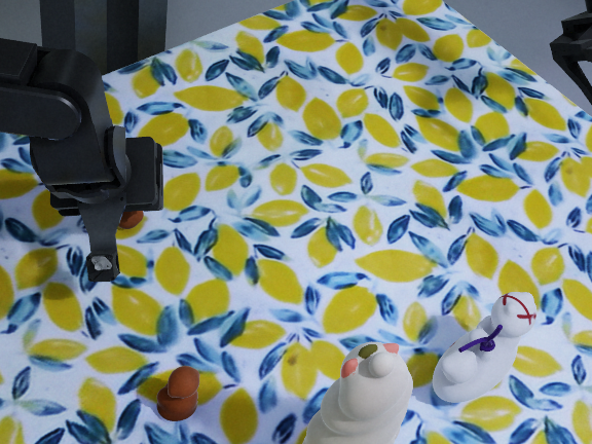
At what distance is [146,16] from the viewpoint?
129.4 centimetres

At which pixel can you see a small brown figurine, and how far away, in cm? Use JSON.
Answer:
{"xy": [175, 394], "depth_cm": 92.3}

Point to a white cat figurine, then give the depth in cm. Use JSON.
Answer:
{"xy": [511, 319], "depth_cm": 96.7}

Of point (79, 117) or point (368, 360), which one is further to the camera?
point (79, 117)

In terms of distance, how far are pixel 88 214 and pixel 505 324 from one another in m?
0.41

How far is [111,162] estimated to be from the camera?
889 mm

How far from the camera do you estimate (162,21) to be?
4.334ft

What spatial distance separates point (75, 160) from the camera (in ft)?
2.88

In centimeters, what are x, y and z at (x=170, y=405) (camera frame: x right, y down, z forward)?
(-11.5, 16.8, 94.2)

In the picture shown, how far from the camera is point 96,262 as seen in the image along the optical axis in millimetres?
951

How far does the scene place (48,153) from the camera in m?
0.87

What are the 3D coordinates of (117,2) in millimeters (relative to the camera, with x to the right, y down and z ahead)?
(-227, -279, 1306)

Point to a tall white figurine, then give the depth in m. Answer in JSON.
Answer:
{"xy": [345, 419], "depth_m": 0.821}

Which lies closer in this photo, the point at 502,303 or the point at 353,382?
the point at 353,382

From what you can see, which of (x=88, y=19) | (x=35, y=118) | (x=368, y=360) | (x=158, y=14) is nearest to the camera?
(x=368, y=360)

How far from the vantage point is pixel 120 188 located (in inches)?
38.15

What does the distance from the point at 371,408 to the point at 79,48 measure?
65.6cm

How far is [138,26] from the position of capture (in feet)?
4.25

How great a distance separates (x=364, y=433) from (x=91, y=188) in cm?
32.6

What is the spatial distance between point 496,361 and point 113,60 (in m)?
0.69
